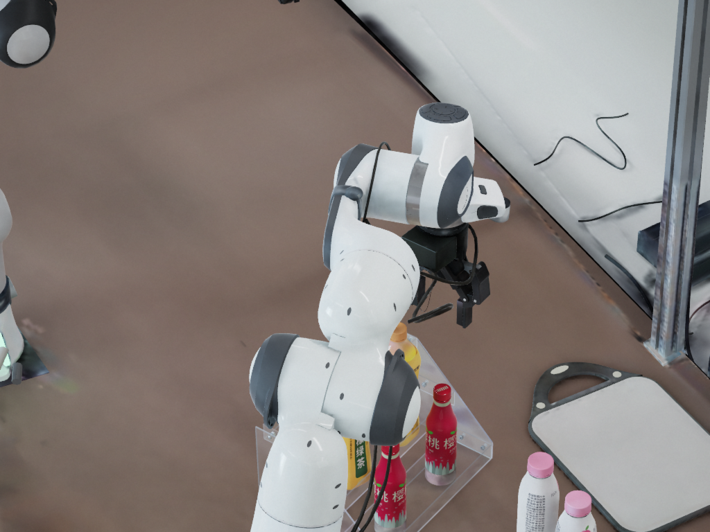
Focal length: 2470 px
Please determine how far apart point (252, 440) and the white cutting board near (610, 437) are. approx 0.57 meters
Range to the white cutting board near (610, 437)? 3.95 meters.
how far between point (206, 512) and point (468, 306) roughly 0.58 meters
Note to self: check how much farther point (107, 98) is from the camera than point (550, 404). Close to 0.69 meters.
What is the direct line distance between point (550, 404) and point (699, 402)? Estimated: 0.25 meters.
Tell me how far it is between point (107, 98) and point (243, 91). Straight line: 0.26 meters.
